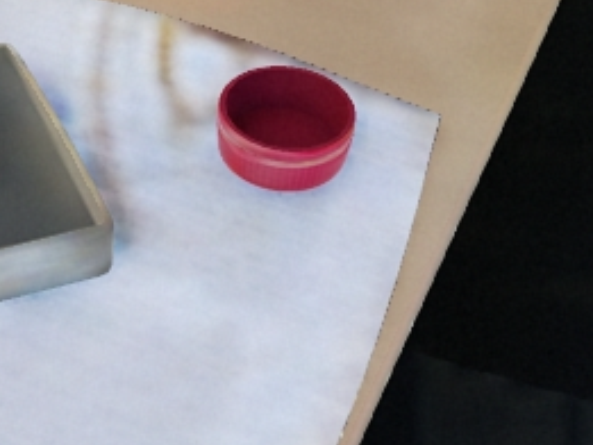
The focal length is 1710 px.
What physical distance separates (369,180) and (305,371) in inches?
3.23

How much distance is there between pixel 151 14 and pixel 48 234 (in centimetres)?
13.4

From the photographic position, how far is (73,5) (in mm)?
573

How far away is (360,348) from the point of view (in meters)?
0.47

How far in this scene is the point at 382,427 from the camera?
119.7cm

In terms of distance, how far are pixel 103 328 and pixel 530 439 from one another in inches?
29.05

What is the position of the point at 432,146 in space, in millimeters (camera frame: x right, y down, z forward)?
(42, -24, 539)

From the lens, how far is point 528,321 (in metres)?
1.18

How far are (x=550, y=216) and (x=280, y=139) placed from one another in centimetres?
75.1

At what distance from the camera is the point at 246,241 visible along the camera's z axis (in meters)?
0.50

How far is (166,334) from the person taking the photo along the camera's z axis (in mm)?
467

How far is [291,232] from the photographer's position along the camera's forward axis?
0.50 meters

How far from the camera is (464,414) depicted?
1166mm

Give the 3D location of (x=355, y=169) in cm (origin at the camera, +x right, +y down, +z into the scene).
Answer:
(1.8, -1.6, 52.7)

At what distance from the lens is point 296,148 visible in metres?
0.50

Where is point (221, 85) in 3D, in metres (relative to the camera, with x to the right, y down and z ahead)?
(-0.024, -0.044, 0.550)

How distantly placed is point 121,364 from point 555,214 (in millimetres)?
835
